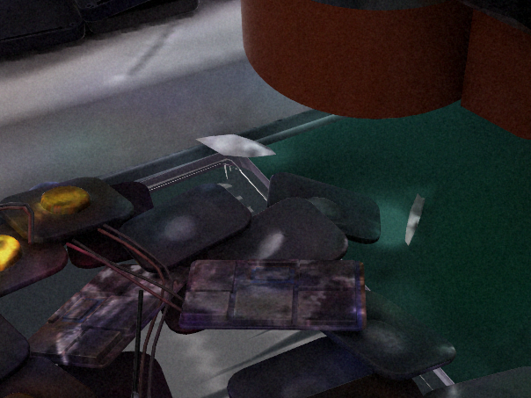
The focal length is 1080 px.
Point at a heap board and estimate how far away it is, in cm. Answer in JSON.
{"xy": [224, 293], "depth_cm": 38.8}
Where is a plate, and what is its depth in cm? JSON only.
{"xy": [92, 206], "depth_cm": 43.5}
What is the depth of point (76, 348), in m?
0.374
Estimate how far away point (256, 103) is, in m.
0.492
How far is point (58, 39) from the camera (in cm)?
47.4
